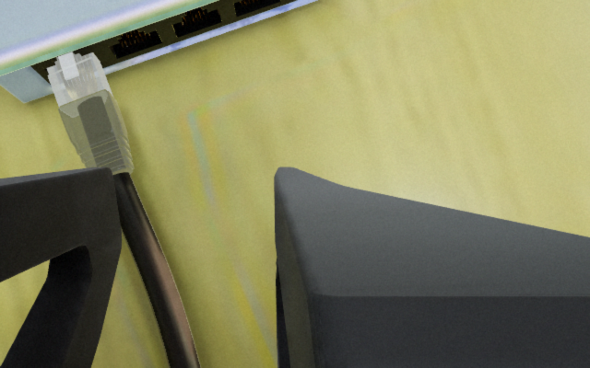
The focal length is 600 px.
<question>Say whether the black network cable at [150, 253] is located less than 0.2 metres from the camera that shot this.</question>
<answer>yes</answer>
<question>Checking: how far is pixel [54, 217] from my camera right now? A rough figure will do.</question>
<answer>From the lens, pixel [54, 217] is about 0.07 metres away.</answer>
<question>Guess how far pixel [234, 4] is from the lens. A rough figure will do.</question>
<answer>The depth at pixel [234, 4] is 0.15 metres.</answer>
